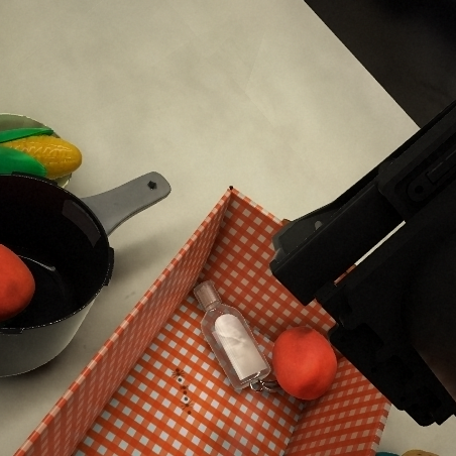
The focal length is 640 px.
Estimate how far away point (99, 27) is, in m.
0.670
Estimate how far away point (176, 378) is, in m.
0.474
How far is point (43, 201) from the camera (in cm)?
44.1
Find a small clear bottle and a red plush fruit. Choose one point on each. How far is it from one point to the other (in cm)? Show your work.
Small clear bottle: pixel (231, 340), depth: about 49.3 cm
Red plush fruit: pixel (303, 368), depth: about 46.7 cm
Offset across the image: about 5.7 cm
Depth offset = 49.3 - 46.7 = 2.6 cm
Distance = sqrt(offset across the image^2 + depth offset^2) = sqrt(5.7^2 + 2.6^2) = 6.3 cm
